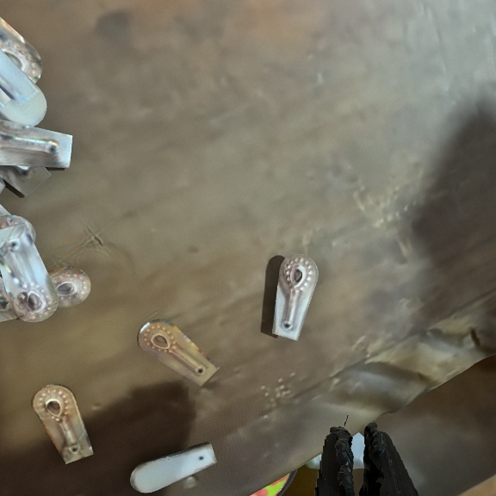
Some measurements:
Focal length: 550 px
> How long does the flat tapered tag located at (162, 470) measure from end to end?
Probably 2.8 centimetres.
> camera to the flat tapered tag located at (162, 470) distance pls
The camera is 18.0 centimetres from the flat tapered tag located at (162, 470).
